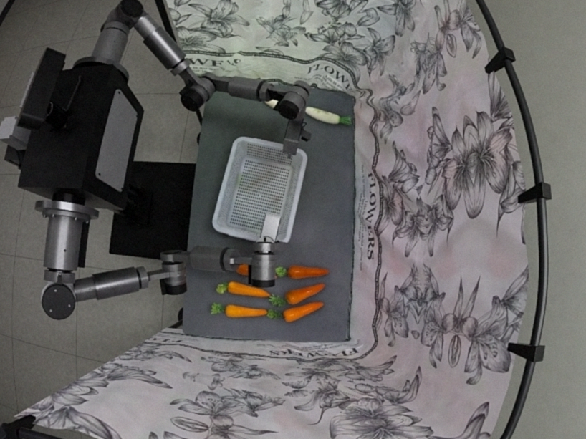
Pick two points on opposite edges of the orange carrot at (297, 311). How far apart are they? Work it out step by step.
Actual size ~ 16.3 cm
Opposite edges: (269, 317), (315, 309)
Size in pixels = sqrt((315 - 269)**2 + (317 - 309)**2) = 47 px
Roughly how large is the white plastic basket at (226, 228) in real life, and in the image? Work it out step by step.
Actual size ~ 34.1 cm
Opposite edges: (249, 239), (270, 141)
Size in pixels = sqrt((270 - 249)**2 + (239 - 141)**2) = 100 px
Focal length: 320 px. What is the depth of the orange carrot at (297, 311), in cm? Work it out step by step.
Depth = focal length * actual size / size in pixels = 320 * 16.3 / 47 = 111.0 cm
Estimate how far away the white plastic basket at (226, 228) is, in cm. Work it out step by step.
Depth = focal length * actual size / size in pixels = 320 * 34.1 / 100 = 109.1 cm
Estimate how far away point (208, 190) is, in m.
1.147
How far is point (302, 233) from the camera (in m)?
1.146
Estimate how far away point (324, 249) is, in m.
1.144
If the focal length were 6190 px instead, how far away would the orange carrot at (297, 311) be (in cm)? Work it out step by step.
Depth = focal length * actual size / size in pixels = 6190 * 16.3 / 47 = 2146.7 cm
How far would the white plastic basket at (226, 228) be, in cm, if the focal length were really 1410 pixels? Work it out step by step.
Depth = focal length * actual size / size in pixels = 1410 * 34.1 / 100 = 480.8 cm
